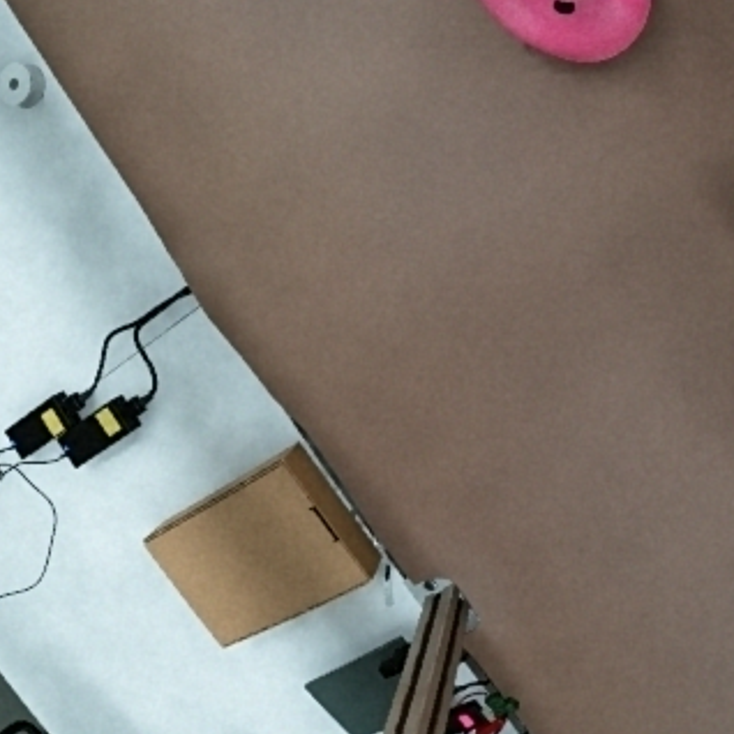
- depth of the carton at (268, 548): 32.4 in
- lens-to-surface at (63, 105) distance: 31.7 in
- closest to lens, the surface at (508, 624) or the surface at (386, 63): The surface at (386, 63)
- the power brick at (91, 435) to the carton at (268, 548) straight line: 10.3 in
- the surface at (506, 555) vs the surface at (633, 98) nearer camera: The surface at (633, 98)
- distance from the surface at (506, 555) to the surface at (303, 481): 9.6 in
